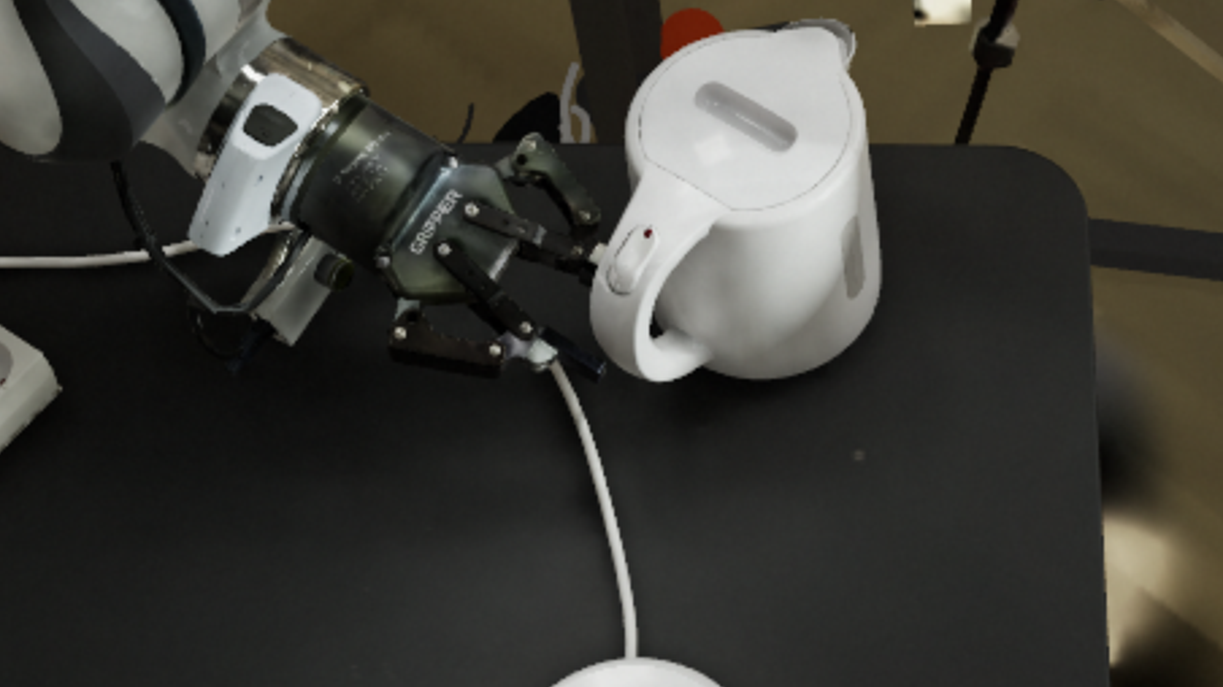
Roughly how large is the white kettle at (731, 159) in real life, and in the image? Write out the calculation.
Physical span ≈ 19.3 cm
Edges: (728, 32), (737, 378)
Span in pixels = √((737 - 728)² + (378 - 32)²) = 346 px
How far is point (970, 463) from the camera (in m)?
1.16
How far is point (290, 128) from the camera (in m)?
1.06
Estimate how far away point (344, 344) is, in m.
1.22
